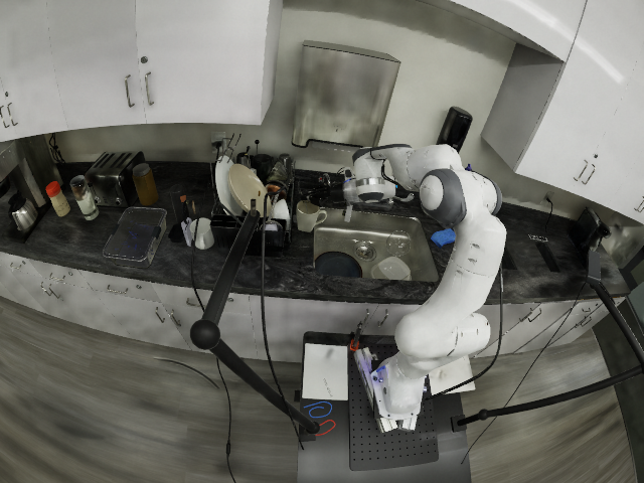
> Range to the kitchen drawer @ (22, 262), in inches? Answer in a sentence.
I'd estimate 34 inches.
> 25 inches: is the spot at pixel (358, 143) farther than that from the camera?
yes
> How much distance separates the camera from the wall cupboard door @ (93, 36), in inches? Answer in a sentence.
It's about 20 inches away.
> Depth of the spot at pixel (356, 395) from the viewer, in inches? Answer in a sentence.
Its depth is about 33 inches.
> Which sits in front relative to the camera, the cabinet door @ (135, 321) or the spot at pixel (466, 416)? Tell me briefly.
Going with the cabinet door @ (135, 321).
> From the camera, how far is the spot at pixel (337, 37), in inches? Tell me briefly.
Depth: 34 inches.
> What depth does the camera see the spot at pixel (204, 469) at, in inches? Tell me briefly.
42 inches from the camera.
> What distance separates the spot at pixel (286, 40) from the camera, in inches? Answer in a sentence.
I'd estimate 34 inches.
